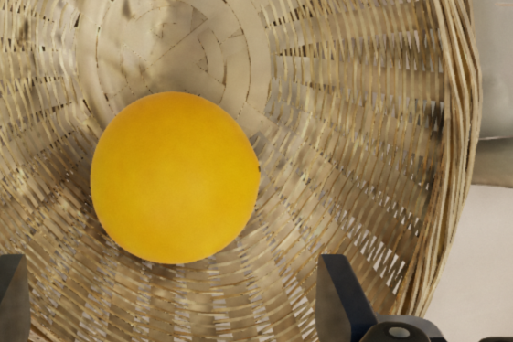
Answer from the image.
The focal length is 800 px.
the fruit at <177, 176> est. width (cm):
5.5
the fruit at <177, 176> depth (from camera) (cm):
24.2
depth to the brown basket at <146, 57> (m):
0.281
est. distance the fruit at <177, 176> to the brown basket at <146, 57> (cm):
6.0
